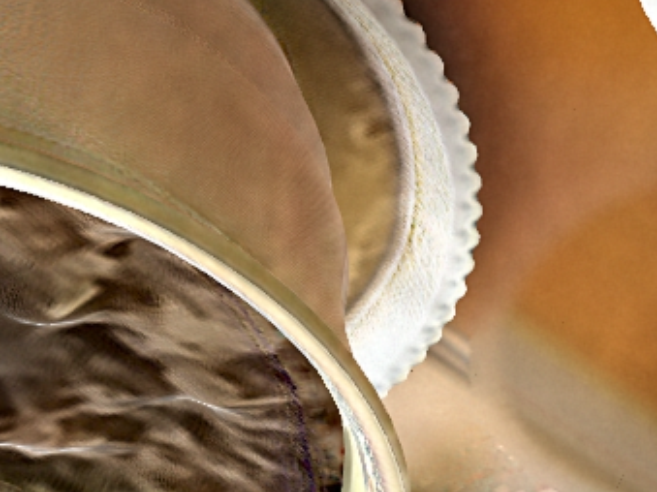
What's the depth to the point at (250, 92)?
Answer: 12.7 in
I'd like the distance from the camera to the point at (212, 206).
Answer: 10.8 in
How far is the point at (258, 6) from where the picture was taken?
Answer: 15.3 in
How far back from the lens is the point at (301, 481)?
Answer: 13.0 in
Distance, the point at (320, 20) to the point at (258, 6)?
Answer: 0.7 in
